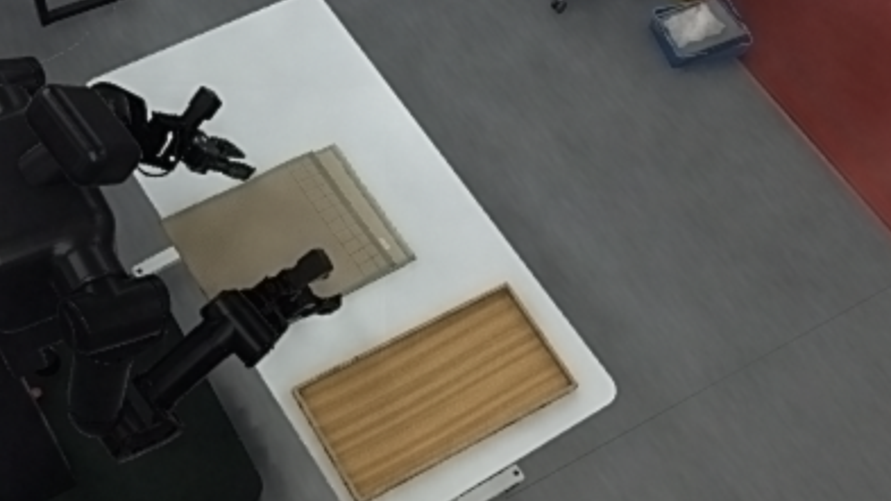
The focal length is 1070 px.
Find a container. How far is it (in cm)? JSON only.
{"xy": [713, 44], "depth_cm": 350.3}
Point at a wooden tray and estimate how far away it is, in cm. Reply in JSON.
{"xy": [486, 377], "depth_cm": 210.9}
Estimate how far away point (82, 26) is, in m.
3.39
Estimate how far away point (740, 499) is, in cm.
290.9
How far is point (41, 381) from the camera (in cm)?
250.5
